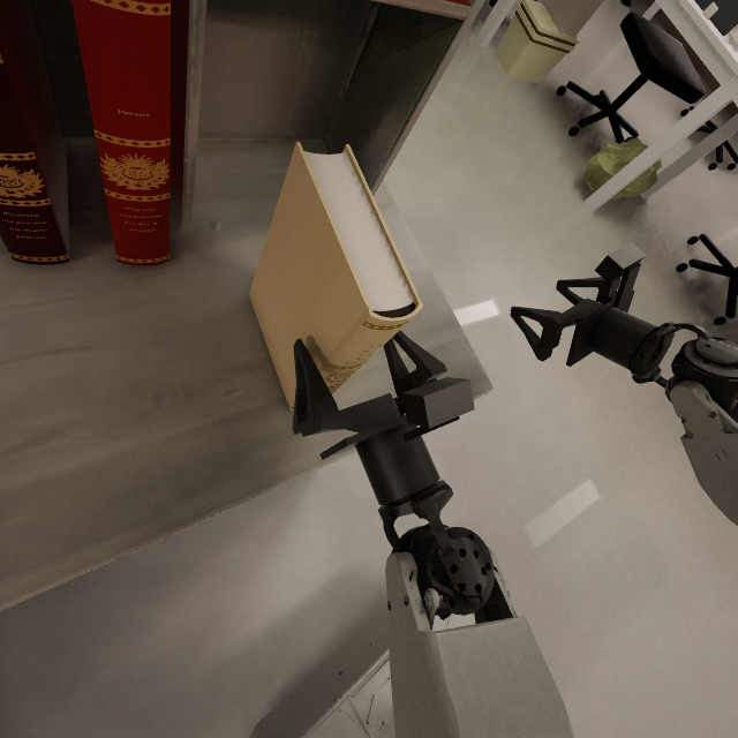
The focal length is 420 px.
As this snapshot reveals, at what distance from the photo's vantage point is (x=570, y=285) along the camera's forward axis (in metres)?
0.58

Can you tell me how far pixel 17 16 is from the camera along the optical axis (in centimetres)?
30.7

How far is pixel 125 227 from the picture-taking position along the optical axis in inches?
16.04

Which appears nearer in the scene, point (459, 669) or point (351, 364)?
point (459, 669)

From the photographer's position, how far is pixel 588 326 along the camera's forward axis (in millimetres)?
493

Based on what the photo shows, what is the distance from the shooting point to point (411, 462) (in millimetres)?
337

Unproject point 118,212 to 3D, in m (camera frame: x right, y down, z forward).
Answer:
(-0.232, -0.145, 0.389)

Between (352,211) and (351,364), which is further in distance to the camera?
(351,364)

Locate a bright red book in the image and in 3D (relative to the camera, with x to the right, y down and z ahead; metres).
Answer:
(127,51), at (-0.153, -0.201, 0.267)

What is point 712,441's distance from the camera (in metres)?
0.42

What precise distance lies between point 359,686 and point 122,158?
35.94 inches

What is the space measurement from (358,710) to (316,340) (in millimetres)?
777

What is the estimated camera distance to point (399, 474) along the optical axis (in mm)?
334

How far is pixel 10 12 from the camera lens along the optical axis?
288 millimetres

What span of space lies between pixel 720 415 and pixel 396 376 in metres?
0.31

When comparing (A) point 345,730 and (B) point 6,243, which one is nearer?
(B) point 6,243

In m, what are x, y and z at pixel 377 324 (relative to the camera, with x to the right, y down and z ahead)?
(0.006, -0.031, 0.294)

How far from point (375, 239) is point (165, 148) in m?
0.19

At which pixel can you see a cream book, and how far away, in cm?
[360, 295], 29.0 cm
